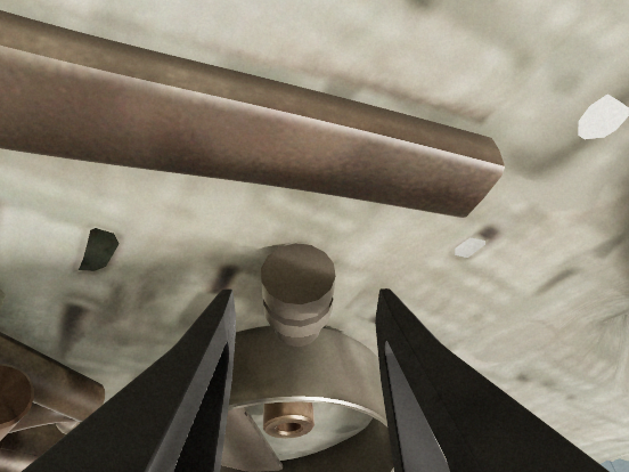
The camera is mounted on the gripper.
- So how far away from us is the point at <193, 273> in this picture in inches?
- I'd say 5.8 inches.
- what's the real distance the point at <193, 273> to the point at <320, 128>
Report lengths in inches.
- Best guess: 3.0 inches.
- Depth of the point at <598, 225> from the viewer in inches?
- Maybe 5.5 inches.
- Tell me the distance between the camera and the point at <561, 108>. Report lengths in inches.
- It's about 4.4 inches away.
